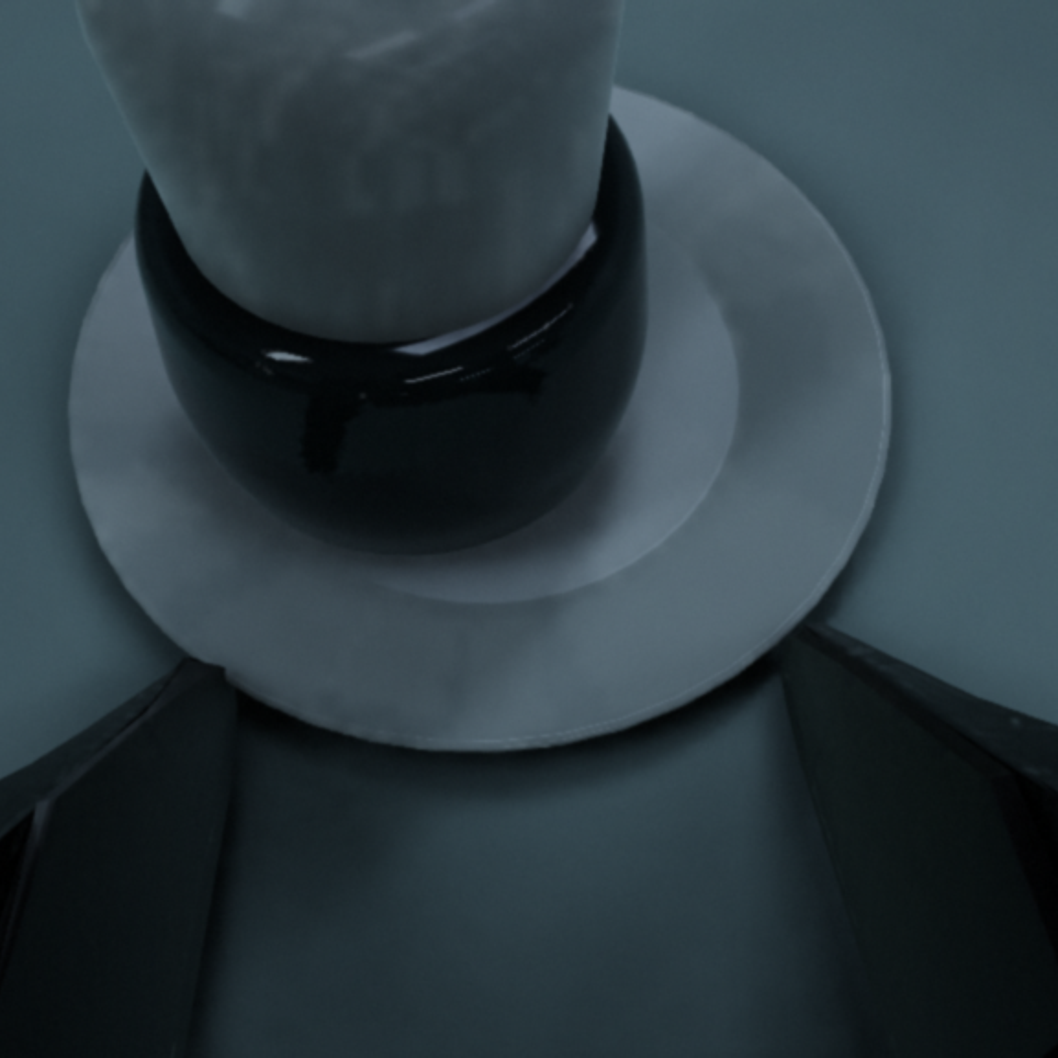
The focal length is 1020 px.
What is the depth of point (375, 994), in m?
0.134
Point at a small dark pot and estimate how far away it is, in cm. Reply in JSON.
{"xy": [245, 384], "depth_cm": 12.1}
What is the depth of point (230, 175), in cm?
9.6
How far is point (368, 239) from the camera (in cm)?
10.2
